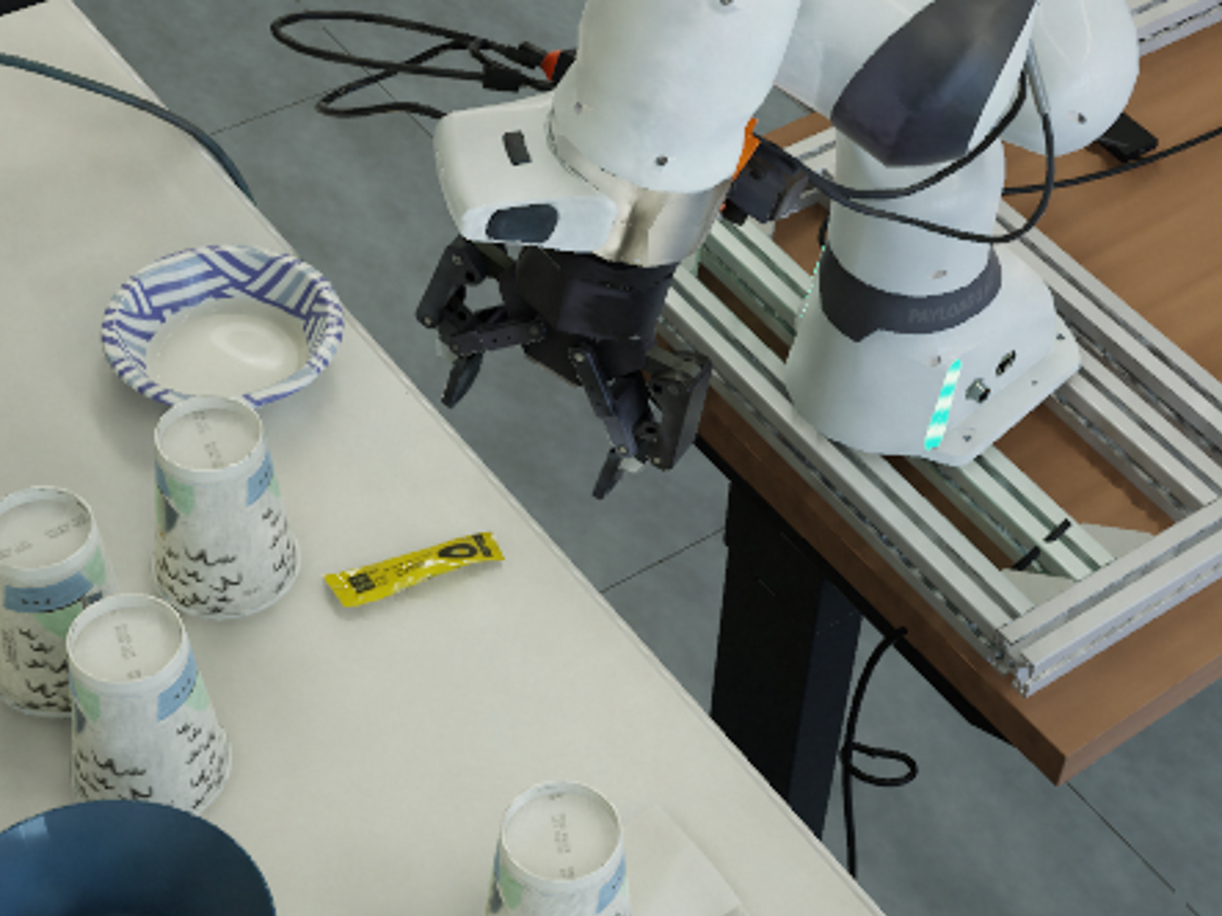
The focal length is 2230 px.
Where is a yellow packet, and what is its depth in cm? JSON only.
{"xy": [415, 564], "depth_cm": 134.2}
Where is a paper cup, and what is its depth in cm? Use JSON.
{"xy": [150, 699], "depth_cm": 115.1}
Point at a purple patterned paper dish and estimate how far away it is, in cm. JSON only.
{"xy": [282, 313], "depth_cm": 147.6}
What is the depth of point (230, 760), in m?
1.243
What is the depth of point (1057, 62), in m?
1.284
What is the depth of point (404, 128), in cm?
295.9
